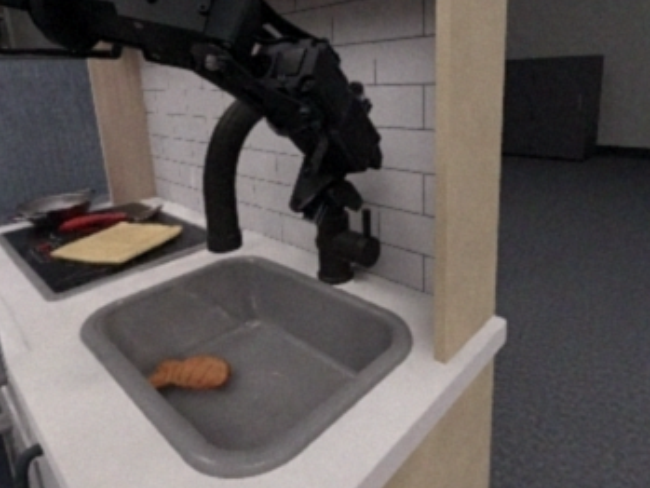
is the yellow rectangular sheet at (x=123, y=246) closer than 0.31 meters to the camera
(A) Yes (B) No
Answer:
(B) No
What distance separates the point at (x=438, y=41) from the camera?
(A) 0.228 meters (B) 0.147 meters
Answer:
(A) 0.228 meters
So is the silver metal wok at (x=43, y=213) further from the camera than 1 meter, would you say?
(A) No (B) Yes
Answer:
(A) No
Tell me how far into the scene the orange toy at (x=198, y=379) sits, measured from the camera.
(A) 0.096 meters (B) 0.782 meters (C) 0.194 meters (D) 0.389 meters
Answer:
(D) 0.389 meters
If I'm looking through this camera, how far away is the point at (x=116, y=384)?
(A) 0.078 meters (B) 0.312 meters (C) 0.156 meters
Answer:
(B) 0.312 meters
